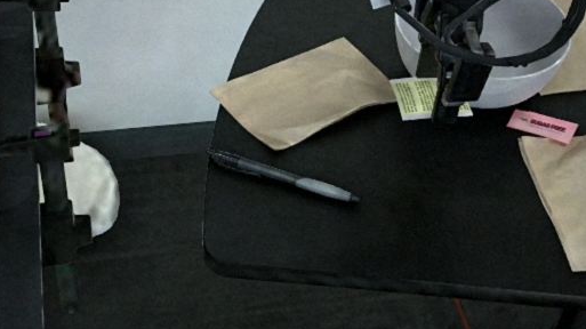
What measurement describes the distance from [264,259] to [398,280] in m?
0.11

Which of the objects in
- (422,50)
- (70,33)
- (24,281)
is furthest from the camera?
(70,33)

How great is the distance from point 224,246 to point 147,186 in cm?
139.6

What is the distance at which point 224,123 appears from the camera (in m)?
1.07

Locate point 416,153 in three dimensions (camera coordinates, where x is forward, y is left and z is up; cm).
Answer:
(106.0, -11.4, 1.0)

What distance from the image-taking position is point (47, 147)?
36.77 inches

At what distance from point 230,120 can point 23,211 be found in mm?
226

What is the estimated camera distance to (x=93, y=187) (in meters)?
2.12

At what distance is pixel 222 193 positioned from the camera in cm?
100.5

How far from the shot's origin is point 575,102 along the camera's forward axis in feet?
3.71

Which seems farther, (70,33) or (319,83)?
(70,33)

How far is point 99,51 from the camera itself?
7.136 ft

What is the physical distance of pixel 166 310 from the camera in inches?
83.42

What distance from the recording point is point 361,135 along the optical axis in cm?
107.3

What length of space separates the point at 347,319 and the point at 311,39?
105.7cm

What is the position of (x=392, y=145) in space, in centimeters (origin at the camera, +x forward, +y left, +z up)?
(106.6, -9.2, 1.8)

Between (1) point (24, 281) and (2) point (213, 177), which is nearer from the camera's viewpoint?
(1) point (24, 281)
